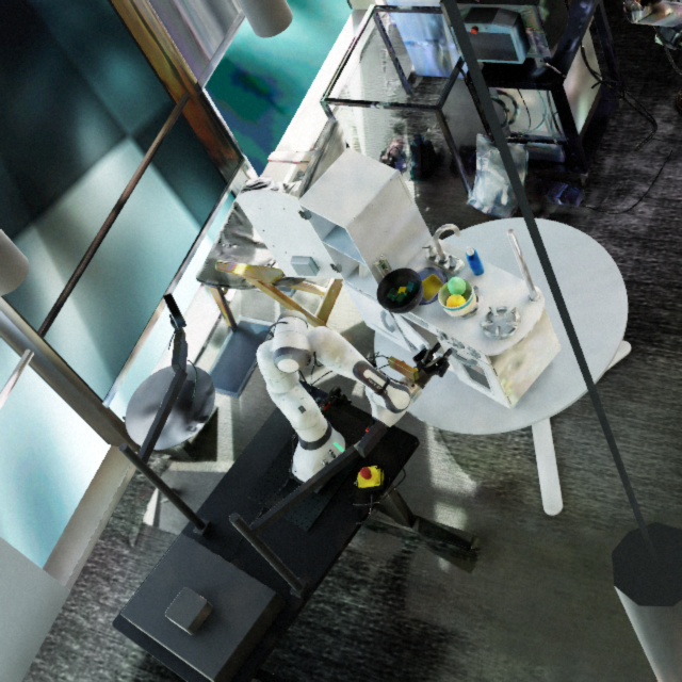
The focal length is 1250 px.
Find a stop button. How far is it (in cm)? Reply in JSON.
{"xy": [373, 482], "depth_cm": 437.4}
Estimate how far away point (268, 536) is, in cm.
446.4
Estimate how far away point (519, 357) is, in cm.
438.8
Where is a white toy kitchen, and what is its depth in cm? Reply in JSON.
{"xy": [346, 224], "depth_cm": 423.4}
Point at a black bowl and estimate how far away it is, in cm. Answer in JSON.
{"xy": [403, 274], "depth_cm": 444.4}
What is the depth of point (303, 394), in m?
4.240
